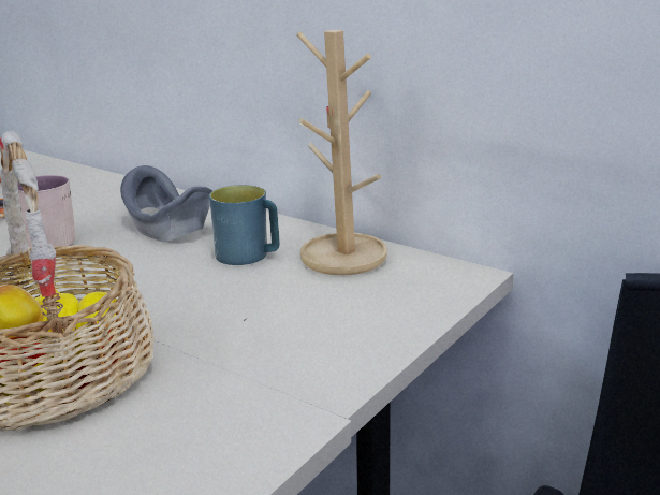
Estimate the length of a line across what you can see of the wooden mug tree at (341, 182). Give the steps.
True size ≈ 33.2 cm
Opposite edges: (340, 30), (343, 274)
Size in the image = √((343 - 340)² + (274 - 30)²) = 244 px
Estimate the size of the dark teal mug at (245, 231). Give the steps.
True size ≈ 12.1 cm
Opposite edges: (241, 184), (249, 264)
Size in the image = √((249 - 241)² + (264 - 184)²) = 80 px
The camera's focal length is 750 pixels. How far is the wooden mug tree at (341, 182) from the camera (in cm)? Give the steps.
Depth = focal length × true size / size in the image = 750 × 33.2 / 244 = 102.0 cm
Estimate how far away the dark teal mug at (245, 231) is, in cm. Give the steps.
Depth = focal length × true size / size in the image = 750 × 12.1 / 80 = 113.4 cm
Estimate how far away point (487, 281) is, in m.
1.027
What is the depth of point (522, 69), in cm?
97.4
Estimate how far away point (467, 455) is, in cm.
118.0
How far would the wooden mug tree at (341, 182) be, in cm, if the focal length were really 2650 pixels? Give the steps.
Depth = focal length × true size / size in the image = 2650 × 33.2 / 244 = 360.6 cm
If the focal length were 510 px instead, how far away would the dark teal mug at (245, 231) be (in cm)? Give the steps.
Depth = focal length × true size / size in the image = 510 × 12.1 / 80 = 77.1 cm
